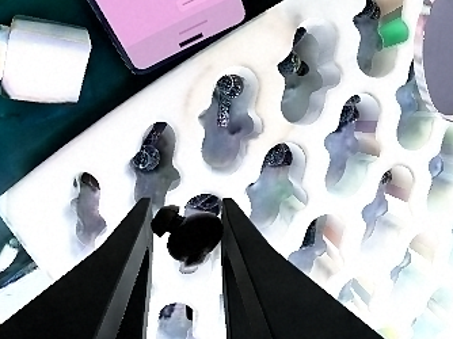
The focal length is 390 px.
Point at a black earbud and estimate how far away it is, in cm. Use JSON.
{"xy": [190, 229], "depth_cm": 10.4}
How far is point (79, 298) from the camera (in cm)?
6.2
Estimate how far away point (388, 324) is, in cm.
21.1
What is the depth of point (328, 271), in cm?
21.1
